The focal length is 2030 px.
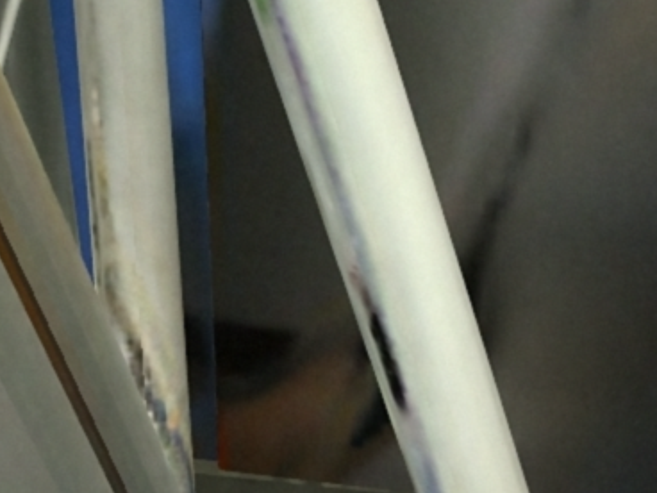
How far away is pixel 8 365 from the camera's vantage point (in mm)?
180

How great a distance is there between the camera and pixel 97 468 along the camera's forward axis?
21.4cm

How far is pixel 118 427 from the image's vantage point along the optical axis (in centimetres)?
23.5

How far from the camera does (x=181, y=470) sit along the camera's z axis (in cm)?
77.2

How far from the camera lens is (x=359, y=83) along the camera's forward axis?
53.8cm

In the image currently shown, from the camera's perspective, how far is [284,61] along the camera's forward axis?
0.537 m

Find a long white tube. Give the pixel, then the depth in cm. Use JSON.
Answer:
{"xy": [456, 393], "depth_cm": 58.7}

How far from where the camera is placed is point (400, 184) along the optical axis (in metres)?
0.555
